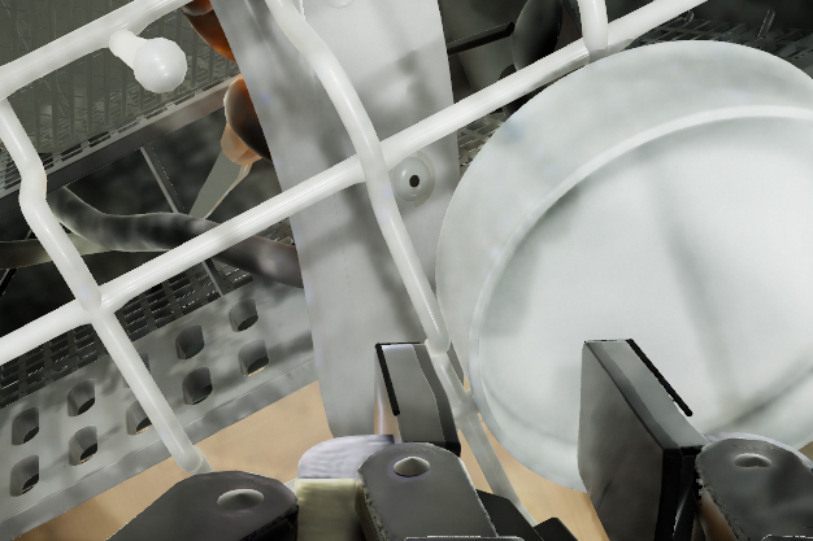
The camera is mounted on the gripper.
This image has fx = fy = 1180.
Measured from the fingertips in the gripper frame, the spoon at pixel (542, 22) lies 0.055 m right, 0.027 m up and 0.233 m forward.
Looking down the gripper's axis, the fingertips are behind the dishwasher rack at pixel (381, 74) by 0.066 m.
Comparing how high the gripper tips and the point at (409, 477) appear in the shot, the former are higher.
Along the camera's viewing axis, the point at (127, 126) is 0.422 m out.
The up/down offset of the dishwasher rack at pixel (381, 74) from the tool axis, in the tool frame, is 0.037 m up.
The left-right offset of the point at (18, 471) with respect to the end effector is 0.106 m left.
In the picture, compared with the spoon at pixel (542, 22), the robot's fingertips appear lower.
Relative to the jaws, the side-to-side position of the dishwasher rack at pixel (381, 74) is 0.013 m left.
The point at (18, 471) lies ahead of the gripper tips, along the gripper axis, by 0.145 m.
